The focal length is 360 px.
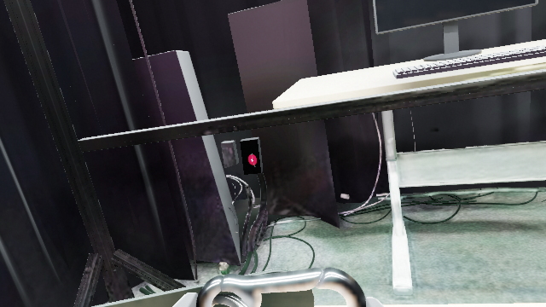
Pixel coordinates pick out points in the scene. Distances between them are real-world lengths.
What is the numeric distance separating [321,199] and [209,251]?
0.617 metres

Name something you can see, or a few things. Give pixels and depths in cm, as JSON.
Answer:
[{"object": "silver carabiner keychain", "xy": [285, 280], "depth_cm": 9.9}]

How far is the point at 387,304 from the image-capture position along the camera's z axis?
125.4 cm

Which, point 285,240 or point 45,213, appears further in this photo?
point 285,240

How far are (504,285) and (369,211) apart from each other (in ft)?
2.407

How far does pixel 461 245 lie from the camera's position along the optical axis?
149.5 cm

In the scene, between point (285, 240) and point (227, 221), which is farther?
point (285, 240)

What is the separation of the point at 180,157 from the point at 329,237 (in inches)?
31.31

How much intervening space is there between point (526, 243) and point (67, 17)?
194.7 centimetres

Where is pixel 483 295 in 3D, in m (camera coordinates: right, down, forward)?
(0.699, 0.472, 1.213)

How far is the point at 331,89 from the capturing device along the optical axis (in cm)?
111.9

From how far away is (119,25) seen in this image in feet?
4.285

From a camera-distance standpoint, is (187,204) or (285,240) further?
(285,240)

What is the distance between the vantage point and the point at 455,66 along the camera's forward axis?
3.392 ft

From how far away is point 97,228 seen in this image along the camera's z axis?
4.134ft

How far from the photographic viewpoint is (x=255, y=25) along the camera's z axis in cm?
175.3

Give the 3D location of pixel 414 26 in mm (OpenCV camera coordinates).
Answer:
(526, -472, 1360)

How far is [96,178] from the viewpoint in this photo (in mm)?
1493
